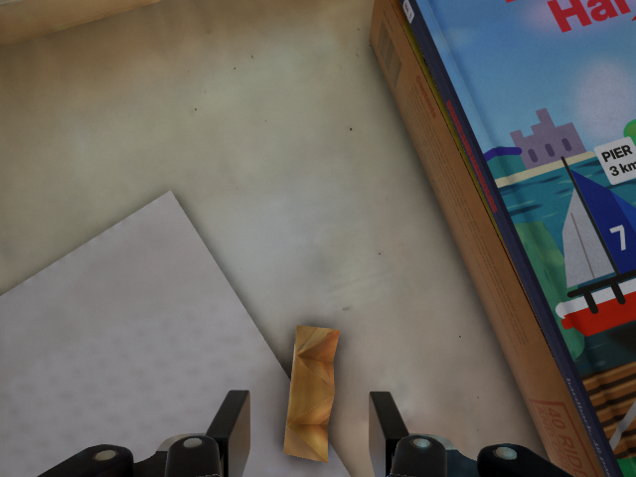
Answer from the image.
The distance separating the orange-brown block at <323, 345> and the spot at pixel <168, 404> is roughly 8.7 cm.
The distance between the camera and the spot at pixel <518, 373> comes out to 22.8 cm.
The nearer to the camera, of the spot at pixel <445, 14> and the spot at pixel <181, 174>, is the spot at pixel <445, 14>.
